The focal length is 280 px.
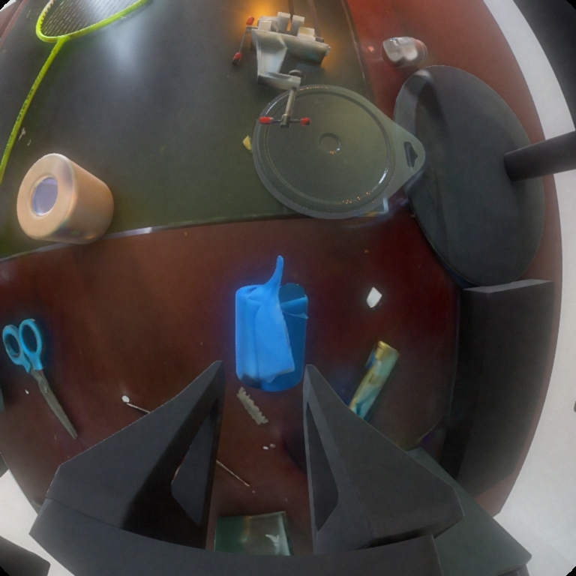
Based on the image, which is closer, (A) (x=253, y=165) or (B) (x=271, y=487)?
(A) (x=253, y=165)

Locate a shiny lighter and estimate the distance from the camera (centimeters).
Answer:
[388,358], 22.5 centimeters

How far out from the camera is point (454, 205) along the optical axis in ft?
0.72

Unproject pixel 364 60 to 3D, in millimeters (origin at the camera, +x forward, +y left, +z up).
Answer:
(208, -79, 234)

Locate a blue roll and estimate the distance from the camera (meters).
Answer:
(268,355), 0.160 meters

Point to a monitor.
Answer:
[482, 157]

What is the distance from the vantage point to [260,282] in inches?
8.42

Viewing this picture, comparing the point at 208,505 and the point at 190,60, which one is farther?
the point at 190,60

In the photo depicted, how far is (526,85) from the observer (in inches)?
9.80

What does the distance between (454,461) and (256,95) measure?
0.43 meters

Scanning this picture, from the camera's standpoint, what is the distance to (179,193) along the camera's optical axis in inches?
7.78

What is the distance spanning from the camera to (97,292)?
19.3cm

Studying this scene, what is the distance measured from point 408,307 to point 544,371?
0.24 meters

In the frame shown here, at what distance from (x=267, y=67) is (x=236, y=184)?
0.359ft

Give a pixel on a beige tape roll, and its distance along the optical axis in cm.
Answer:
(62, 205), 12.6 cm

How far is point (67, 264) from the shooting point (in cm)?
18.6

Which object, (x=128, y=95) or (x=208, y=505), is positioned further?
(x=128, y=95)

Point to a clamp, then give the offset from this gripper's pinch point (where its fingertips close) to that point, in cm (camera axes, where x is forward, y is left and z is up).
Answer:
(271, 35), offset (5.9, 0.4, 25.2)

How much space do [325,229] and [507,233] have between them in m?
0.21

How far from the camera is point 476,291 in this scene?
0.734 feet

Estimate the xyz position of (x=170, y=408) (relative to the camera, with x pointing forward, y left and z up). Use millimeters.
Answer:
(64, 31, -32)

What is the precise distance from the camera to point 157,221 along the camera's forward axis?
0.646 ft
